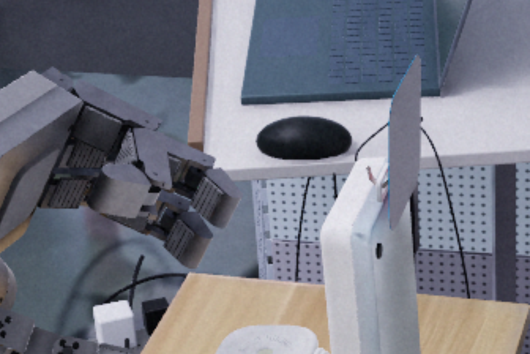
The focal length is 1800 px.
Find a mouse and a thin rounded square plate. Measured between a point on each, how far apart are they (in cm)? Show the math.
Mouse: at (303, 146), depth ~ 182.1 cm
Thin rounded square plate: at (404, 163), depth ~ 93.3 cm
Offset across the image ~ 7.2 cm
Depth offset = 182.1 - 93.3 = 88.8 cm
Straight-line distance = sqrt(offset across the image**2 + depth offset**2) = sqrt(7.2**2 + 88.8**2) = 89.1 cm
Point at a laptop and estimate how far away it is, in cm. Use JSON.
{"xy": [287, 57], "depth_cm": 202.4}
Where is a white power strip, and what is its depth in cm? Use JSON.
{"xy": [366, 282], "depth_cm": 93.5}
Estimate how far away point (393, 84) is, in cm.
193.4
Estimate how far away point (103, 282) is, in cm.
296.9
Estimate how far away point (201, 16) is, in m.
2.151
